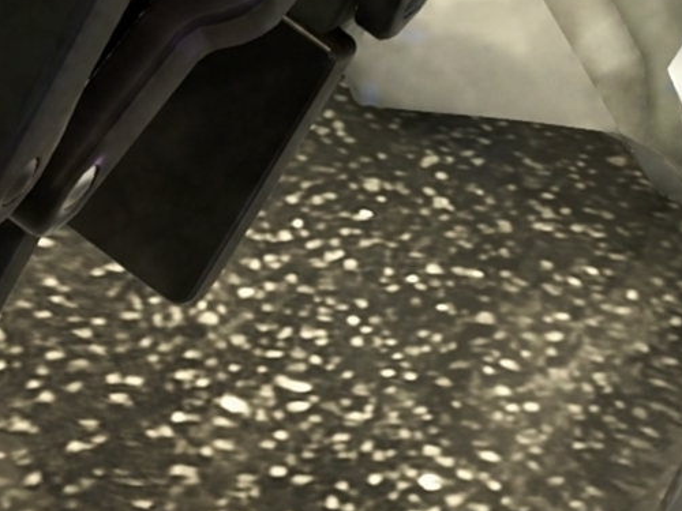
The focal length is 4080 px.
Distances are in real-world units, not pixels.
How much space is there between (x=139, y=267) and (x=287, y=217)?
16.9 centimetres

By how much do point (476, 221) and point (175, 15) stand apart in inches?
10.37

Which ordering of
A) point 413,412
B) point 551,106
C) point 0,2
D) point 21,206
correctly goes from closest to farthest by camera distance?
point 0,2 < point 21,206 < point 413,412 < point 551,106

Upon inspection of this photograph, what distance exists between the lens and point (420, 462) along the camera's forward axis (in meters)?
0.58

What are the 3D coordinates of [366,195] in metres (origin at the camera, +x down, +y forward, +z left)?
(-0.009, 0.636, -0.004)

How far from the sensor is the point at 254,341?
0.60 m

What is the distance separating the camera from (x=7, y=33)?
13.48 inches

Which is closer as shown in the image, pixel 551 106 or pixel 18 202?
pixel 18 202

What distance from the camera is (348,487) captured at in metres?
0.57

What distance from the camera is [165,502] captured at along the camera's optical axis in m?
0.57

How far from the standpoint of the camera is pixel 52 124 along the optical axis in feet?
1.16

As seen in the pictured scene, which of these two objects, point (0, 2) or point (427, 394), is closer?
point (0, 2)

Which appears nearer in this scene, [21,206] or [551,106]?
[21,206]

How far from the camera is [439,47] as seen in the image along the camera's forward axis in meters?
0.63

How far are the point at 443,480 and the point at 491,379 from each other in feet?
0.09

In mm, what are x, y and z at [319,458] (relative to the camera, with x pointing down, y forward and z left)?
(29, 576, 3)

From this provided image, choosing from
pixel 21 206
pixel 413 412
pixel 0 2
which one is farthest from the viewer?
pixel 413 412

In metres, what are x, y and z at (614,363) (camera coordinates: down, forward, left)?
(0.016, 0.601, -0.040)

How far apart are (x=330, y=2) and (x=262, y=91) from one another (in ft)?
0.04

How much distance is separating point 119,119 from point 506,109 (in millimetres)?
273

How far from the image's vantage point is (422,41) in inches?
24.85

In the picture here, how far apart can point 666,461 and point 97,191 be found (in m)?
0.14

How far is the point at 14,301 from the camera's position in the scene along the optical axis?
60.5cm
